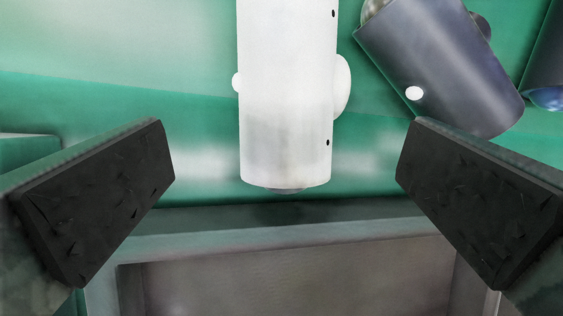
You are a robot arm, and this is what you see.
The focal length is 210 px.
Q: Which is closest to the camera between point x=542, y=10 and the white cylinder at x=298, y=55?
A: the white cylinder at x=298, y=55
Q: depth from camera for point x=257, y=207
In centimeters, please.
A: 15 cm
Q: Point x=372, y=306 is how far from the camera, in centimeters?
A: 18 cm
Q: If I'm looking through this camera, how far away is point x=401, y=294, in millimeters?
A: 179 mm
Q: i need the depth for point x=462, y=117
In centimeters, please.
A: 13 cm
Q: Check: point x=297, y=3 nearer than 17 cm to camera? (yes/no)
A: yes
